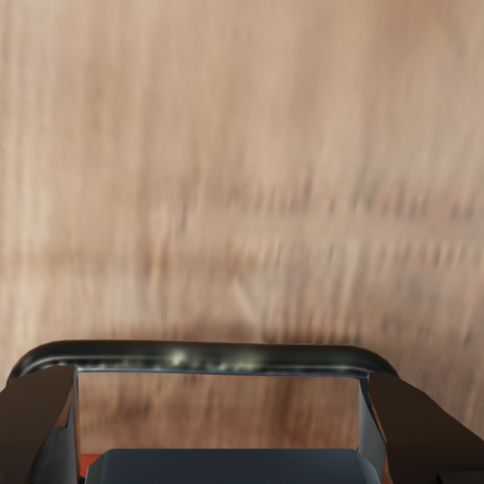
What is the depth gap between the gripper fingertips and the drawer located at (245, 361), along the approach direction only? 3.9 cm along the approach axis.
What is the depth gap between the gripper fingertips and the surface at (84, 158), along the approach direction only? 7.9 cm along the approach axis.
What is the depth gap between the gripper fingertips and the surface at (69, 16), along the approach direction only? 7.9 cm along the approach axis.
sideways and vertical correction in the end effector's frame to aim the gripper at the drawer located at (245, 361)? Shift 0.9 cm to the right and 1.5 cm down.
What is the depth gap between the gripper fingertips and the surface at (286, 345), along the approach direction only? 4.3 cm along the approach axis.
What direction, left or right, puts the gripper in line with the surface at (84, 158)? That's left.
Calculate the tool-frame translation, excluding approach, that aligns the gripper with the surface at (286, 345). To line the gripper up with the surface at (286, 345) in its own frame, it should move 2.0 cm to the right and 1.3 cm down.
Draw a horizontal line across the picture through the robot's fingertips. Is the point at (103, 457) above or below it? The point at (103, 457) appears below the robot's fingertips in the picture.
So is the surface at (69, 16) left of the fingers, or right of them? That's left.
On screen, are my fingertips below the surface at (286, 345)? Yes.
